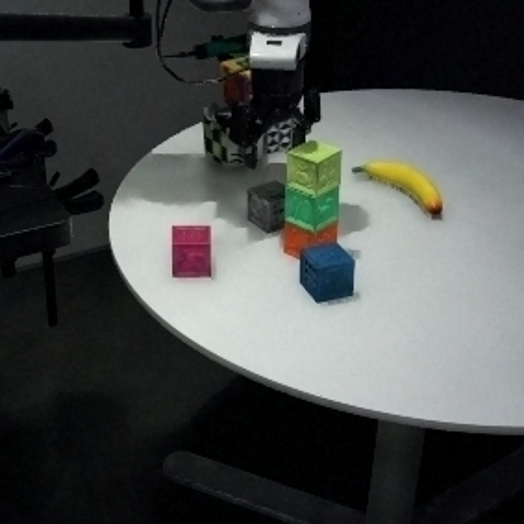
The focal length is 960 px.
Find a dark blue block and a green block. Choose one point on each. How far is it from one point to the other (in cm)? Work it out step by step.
Dark blue block: at (323, 269), depth ≈ 123.0 cm
Green block: at (299, 204), depth ≈ 131.2 cm
Gap in the image plane ≈ 8.3 cm
Depth gap = 131.2 - 123.0 = 8.2 cm
Distance = sqrt(gap in the image plane^2 + depth gap^2) = sqrt(8.3^2 + 8.2^2) = 11.7 cm
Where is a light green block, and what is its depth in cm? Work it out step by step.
Pixel: (323, 173)
Opposite edges: (287, 167), (340, 170)
Size in the image = sqrt((340 - 287)^2 + (170 - 167)^2) = 53 px
Physical size ≈ 7.2 cm
Distance = focal length * physical size / size in the image = 960 * 7.2 / 53 = 130.4 cm
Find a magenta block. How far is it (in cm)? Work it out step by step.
Pixel: (186, 250)
Opposite edges: (191, 226), (191, 277)
Size in the image = 277 - 226 = 51 px
Physical size ≈ 7.2 cm
Distance = focal length * physical size / size in the image = 960 * 7.2 / 51 = 135.5 cm
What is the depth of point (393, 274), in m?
1.303
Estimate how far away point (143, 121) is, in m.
2.709
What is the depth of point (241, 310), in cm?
124.1
